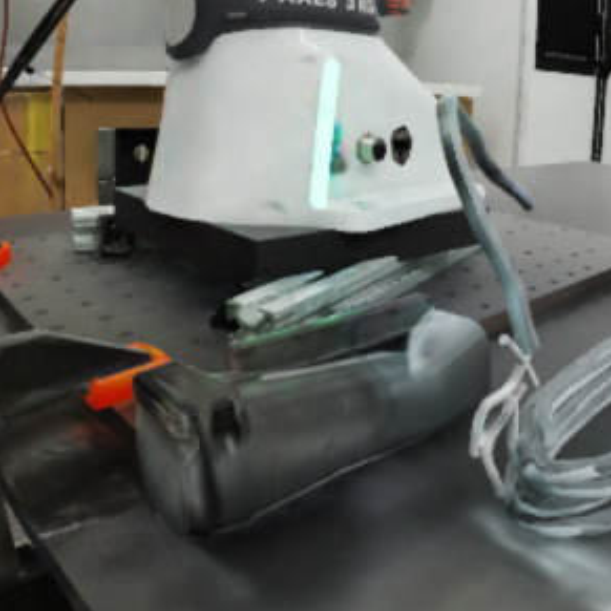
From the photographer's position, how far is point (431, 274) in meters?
0.419

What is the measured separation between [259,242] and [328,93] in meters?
0.084

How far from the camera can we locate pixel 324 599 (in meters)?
0.178

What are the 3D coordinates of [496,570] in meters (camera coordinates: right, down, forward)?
(0.054, 0.080, 0.187)

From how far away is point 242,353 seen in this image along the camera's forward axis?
8.83 inches

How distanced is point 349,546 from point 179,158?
229mm

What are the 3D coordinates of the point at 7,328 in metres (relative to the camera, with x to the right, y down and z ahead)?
(-0.161, 0.016, 0.348)

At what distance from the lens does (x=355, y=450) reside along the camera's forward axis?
229 millimetres

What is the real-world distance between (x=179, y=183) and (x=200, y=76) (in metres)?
0.057

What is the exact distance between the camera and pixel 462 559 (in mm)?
193

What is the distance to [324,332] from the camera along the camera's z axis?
24.6cm

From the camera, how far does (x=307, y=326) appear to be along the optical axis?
0.246 meters

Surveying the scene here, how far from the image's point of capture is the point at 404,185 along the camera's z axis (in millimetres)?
398

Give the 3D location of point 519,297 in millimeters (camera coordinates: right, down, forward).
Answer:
(56, -2, 174)

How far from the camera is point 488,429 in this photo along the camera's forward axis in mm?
196

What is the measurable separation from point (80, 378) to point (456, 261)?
0.950 ft

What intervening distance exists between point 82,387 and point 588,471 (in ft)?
0.575
